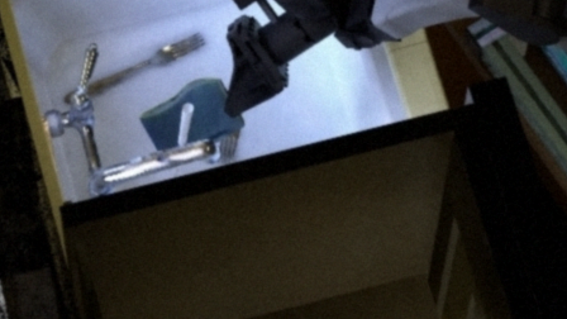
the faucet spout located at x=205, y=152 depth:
13.0 feet
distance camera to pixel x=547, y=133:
13.9 feet
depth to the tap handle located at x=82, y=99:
13.1 feet
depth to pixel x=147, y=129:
13.7 feet
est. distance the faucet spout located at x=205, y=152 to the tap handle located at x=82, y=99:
0.6 feet
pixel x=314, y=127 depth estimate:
14.4 feet
